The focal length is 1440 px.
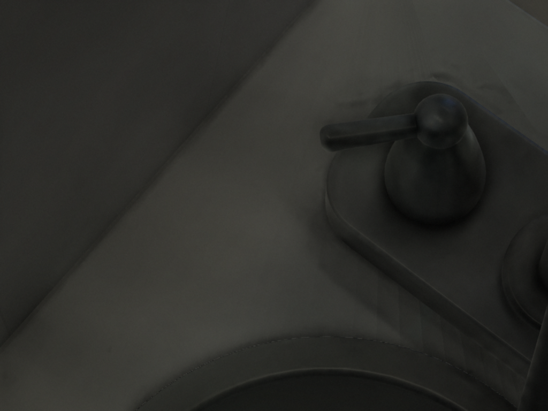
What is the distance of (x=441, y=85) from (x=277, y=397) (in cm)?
10.9

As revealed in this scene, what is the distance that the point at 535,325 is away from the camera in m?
0.414

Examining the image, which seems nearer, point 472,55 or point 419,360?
point 419,360

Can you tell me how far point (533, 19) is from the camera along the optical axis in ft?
1.538

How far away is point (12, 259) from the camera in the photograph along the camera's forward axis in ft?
1.343

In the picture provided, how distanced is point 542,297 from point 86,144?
13.8cm

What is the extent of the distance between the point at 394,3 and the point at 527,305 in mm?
117

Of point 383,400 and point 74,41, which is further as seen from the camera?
point 383,400

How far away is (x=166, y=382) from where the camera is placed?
436mm

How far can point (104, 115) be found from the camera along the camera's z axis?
1.310ft

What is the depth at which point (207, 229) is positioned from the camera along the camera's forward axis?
0.452 metres

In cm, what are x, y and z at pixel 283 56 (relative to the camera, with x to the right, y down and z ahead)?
(0.3, -4.9, 47.1)

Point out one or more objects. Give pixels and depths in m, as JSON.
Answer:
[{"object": "tap knob", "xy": [439, 148], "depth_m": 0.394}]

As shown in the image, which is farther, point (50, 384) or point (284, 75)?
point (284, 75)

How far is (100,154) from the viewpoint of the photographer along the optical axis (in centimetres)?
41.4

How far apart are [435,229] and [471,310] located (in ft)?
0.089

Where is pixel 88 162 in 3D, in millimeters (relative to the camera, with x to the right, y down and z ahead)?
(-53, -12, 410)

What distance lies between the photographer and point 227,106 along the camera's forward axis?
466 mm
